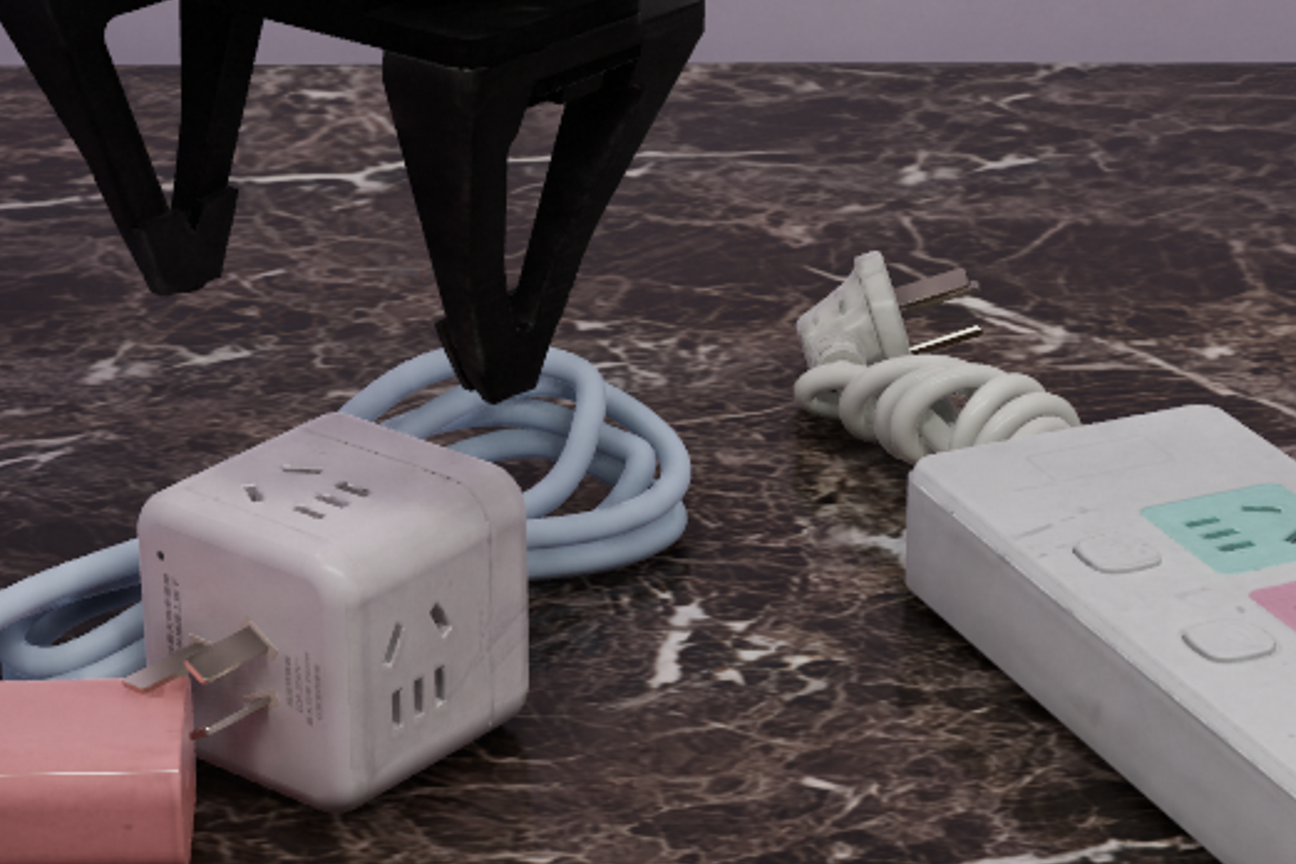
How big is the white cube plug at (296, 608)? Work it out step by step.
Real size ≈ 7.8 cm
Edges: (141, 594), (528, 631)
Apparent size = √((528 − 141)² + (631 − 594)²) = 389 px
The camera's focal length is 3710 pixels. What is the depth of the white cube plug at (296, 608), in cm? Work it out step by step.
Depth = focal length × real size ÷ apparent size = 3710 × 7.8 ÷ 389 = 74.4 cm
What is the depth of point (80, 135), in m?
0.708
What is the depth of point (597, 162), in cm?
67.0
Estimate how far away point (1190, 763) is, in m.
0.704
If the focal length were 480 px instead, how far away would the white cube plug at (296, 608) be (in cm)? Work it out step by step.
Depth = focal length × real size ÷ apparent size = 480 × 7.8 ÷ 389 = 9.6 cm
